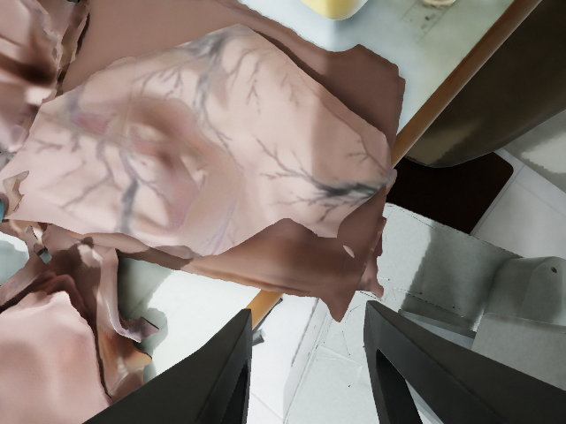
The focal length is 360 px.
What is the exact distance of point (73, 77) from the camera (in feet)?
0.724

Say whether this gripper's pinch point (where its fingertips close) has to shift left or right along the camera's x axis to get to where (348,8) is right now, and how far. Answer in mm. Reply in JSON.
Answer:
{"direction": "right", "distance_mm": 30}

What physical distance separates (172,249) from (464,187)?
970 millimetres

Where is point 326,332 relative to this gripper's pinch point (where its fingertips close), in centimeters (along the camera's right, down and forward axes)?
(7.5, 19.4, 57.0)

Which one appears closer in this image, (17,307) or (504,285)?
(17,307)

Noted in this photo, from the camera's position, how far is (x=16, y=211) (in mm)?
196

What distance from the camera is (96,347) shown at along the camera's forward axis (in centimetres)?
18.9

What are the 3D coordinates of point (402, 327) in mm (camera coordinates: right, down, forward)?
(27, 26, 81)

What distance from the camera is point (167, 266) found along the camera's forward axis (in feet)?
0.660

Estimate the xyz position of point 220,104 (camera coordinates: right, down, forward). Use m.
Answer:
(-0.037, -0.064, 0.214)

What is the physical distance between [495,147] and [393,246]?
12.76 inches

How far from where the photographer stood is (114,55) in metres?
0.223

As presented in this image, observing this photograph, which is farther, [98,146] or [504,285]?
[504,285]

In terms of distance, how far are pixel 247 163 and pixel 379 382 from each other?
0.140m

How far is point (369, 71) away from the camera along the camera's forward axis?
0.728 feet

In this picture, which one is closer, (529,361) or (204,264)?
(204,264)

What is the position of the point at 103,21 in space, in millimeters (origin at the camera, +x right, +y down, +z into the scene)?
(-113, -120, 228)

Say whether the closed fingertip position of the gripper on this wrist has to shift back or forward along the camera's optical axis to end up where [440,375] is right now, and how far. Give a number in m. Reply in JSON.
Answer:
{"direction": "back", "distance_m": 0.050}

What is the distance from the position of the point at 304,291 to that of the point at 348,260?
3.0 cm

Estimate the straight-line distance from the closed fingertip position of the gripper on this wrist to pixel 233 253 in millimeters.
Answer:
94

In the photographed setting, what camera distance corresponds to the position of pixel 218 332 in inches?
3.38

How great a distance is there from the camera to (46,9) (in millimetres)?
207

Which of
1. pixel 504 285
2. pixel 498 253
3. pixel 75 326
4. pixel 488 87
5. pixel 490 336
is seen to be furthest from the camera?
pixel 498 253

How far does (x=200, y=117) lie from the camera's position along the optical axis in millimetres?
215

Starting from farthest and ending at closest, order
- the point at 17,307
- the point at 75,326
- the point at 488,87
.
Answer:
the point at 488,87
the point at 75,326
the point at 17,307

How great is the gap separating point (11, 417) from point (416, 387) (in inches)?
7.52

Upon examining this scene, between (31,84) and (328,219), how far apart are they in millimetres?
193
